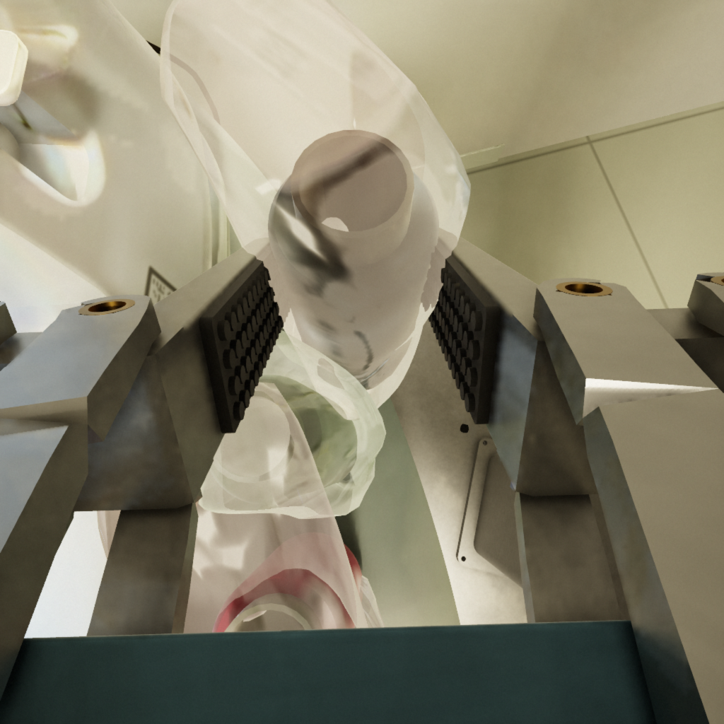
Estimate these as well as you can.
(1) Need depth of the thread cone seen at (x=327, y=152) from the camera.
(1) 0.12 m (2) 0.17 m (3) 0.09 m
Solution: (3)
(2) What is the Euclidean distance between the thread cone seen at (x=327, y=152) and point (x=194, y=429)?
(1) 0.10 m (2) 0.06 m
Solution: (2)
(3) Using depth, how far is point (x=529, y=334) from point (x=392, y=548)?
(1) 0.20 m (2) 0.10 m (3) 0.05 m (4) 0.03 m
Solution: (1)
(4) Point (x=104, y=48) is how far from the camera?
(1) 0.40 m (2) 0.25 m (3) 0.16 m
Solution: (3)
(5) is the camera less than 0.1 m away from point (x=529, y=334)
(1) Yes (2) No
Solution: (1)
